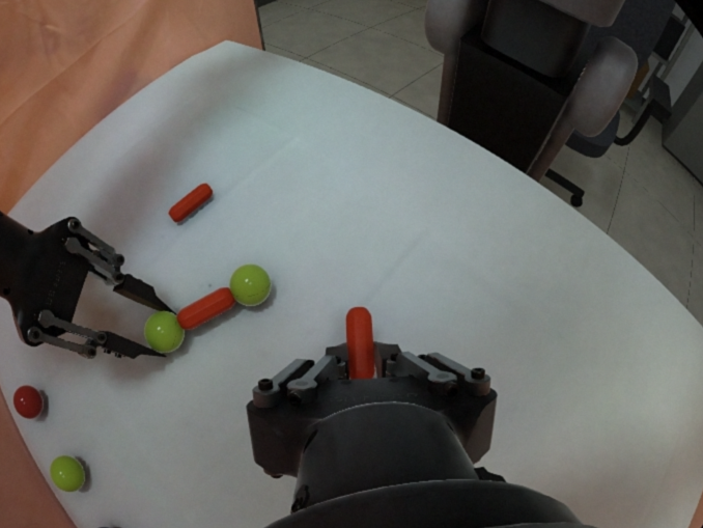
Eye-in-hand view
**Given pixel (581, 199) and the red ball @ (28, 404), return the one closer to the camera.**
red ball @ (28, 404)

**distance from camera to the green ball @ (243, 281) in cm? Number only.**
25.4

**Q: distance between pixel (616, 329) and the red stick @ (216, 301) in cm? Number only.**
38.2

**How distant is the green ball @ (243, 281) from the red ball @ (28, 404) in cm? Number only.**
25.5

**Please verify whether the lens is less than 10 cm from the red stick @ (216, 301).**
No

